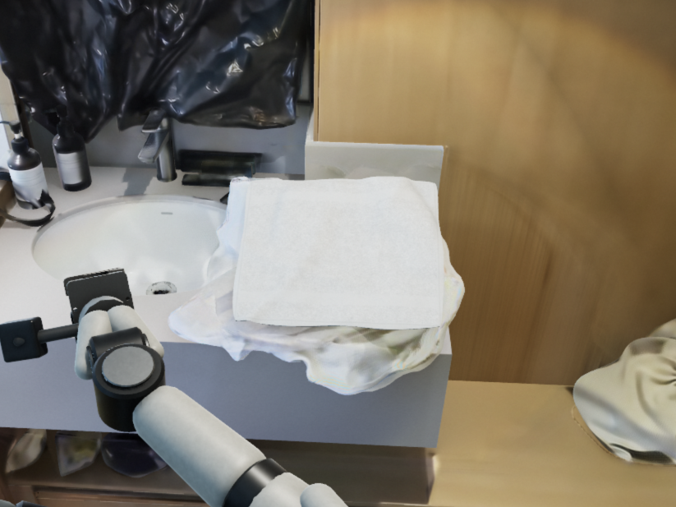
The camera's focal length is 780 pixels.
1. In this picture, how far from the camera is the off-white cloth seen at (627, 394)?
Roughly 5.2 ft
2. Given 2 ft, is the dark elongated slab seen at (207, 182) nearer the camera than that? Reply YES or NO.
NO
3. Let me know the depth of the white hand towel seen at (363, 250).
Roughly 4.0 ft
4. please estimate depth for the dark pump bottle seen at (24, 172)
Roughly 4.8 ft
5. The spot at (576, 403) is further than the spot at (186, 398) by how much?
Roughly 3.2 ft
